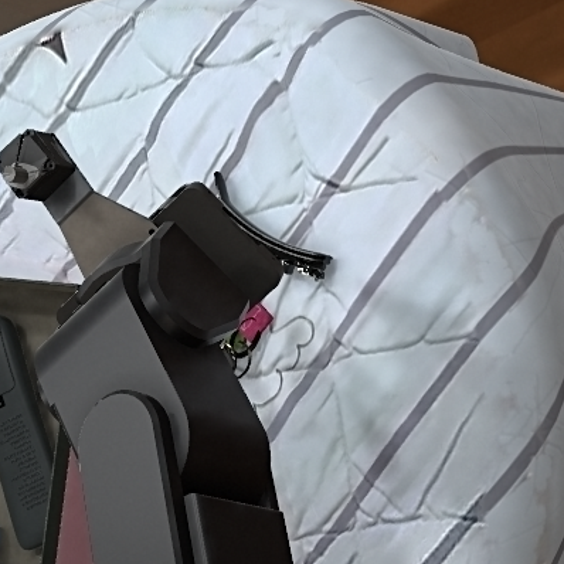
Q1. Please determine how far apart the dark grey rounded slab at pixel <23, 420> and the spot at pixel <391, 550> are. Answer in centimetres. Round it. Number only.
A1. 26

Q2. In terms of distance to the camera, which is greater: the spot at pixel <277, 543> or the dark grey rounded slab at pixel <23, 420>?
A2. dark grey rounded slab at pixel <23, 420>

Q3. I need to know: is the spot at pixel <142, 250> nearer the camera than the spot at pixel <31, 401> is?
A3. Yep.

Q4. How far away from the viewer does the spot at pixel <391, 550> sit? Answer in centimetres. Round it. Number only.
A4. 84

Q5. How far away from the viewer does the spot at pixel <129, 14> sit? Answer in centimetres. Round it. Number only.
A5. 98

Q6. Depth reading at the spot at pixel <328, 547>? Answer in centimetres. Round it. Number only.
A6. 86

